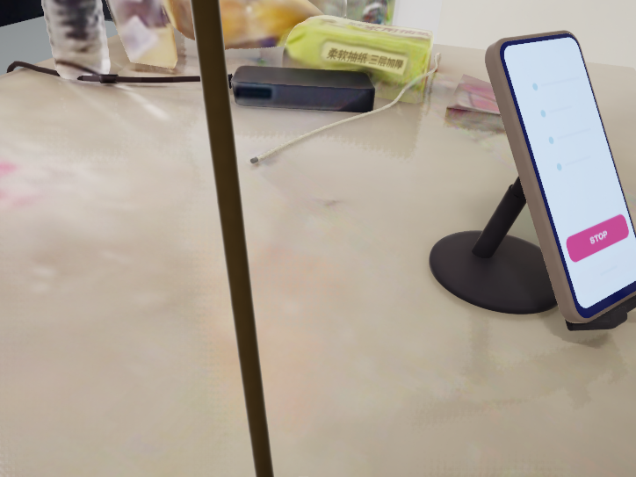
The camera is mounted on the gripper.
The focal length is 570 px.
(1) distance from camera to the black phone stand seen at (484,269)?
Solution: around 39.5 cm
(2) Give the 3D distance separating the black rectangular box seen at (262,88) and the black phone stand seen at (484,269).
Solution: around 37.2 cm
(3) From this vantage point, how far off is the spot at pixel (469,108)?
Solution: around 67.7 cm
